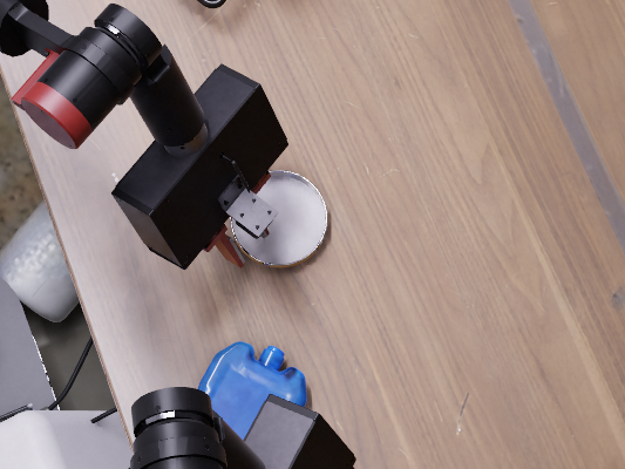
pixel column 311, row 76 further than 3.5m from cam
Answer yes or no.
No
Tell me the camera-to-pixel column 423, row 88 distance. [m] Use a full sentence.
The range from the camera to pixel column 423, row 88 is 1.65m.
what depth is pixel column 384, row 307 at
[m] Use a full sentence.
Measured from the camera, pixel column 384, row 307 is 1.58m away.
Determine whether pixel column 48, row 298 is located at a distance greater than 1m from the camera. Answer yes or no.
Yes
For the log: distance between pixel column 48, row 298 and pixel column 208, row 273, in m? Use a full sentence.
Measured point to point, pixel column 48, row 298 and pixel column 208, row 273 are 0.81m apart.
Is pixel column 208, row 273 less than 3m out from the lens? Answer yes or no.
Yes
